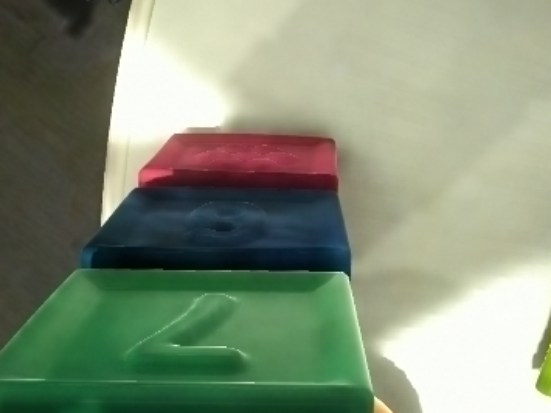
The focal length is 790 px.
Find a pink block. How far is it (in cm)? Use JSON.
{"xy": [284, 165], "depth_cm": 23.4}
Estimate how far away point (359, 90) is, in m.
0.262
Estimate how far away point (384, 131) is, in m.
0.266
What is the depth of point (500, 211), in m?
0.272
